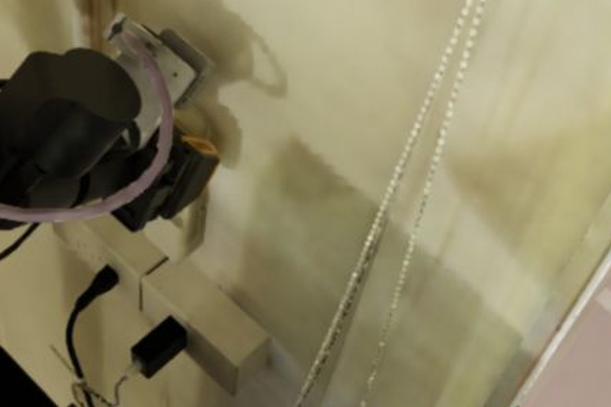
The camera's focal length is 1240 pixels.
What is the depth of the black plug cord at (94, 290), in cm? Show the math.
Actual span ≈ 4.6 cm
Edge pixels: (79, 306), (114, 271)
Span in the image = √((114 − 79)² + (306 − 271)²) = 49 px
Depth = focal length × actual span / span in the image = 1240 × 4.6 / 49 = 116.4 cm
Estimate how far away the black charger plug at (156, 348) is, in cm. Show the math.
Actual span ≈ 6.7 cm
Edge pixels: (125, 376), (182, 326)
Span in the image = √((182 − 125)² + (376 − 326)²) = 76 px
Depth = focal length × actual span / span in the image = 1240 × 6.7 / 76 = 109.3 cm
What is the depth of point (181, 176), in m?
0.879
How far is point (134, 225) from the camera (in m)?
0.871
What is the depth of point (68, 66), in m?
0.733
